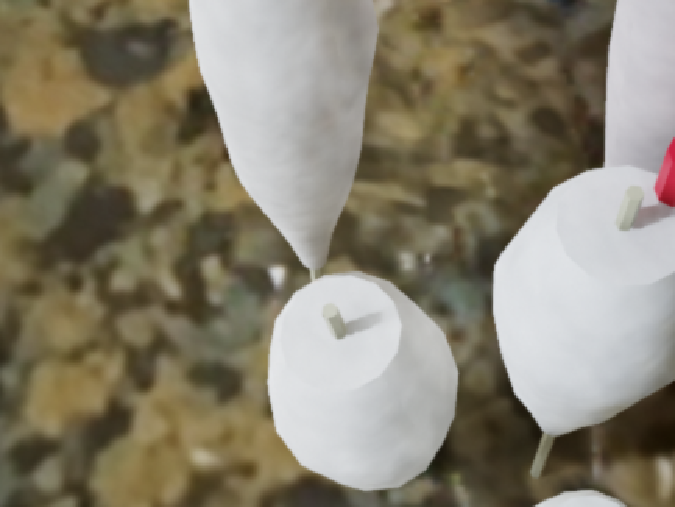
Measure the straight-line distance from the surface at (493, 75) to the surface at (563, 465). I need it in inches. ~3 inches
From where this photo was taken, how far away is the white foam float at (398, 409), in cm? It's roughly 12 centimetres from the lens.
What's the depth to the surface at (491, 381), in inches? About 7 inches.
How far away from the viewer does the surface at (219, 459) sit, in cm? Estimated at 17 centimetres.
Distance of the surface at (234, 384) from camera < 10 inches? yes
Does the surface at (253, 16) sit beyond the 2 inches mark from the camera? yes
